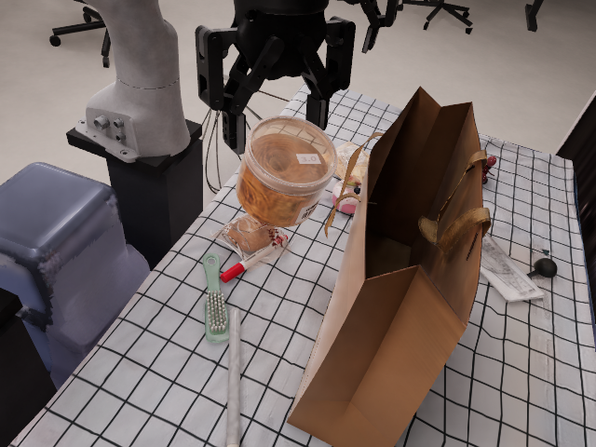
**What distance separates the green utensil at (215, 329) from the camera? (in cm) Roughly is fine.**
64 centimeters.

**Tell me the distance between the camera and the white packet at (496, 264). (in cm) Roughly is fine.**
82 centimeters.

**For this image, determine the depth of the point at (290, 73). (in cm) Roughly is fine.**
38 centimeters.

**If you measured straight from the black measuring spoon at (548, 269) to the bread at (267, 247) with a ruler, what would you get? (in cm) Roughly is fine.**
51 centimeters.

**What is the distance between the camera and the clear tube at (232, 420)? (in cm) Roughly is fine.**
56 centimeters.

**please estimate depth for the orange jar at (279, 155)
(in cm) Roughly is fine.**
40 centimeters.

